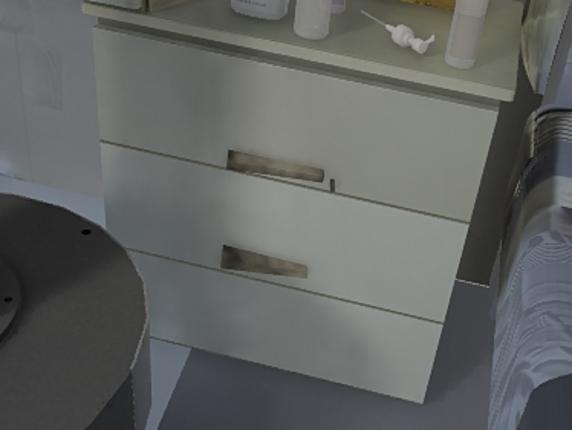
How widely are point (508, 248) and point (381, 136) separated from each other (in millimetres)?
243

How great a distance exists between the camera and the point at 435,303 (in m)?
1.123

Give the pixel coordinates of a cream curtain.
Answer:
(545, 20)

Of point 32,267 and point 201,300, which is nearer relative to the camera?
point 32,267

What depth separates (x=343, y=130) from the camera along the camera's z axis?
101.8cm

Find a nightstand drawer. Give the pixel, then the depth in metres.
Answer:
(214, 211), 1.150 metres

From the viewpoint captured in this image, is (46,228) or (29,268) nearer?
(29,268)

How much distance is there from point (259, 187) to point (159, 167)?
0.498 ft

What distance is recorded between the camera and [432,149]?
994 millimetres

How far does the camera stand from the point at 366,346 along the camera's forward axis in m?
1.205

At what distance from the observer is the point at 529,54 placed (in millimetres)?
1129

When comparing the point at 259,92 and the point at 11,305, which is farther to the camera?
the point at 259,92

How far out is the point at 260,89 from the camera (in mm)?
1022

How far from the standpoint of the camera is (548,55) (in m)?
1.112

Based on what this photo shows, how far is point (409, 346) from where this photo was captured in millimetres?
1180

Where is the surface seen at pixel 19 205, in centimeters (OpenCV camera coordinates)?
(-35.6, -1.2, 105.5)

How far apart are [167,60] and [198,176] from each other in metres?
0.176

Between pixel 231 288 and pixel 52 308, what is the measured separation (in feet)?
1.230

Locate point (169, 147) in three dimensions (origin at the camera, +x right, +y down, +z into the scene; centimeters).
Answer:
(-16.6, -9.6, 111.3)
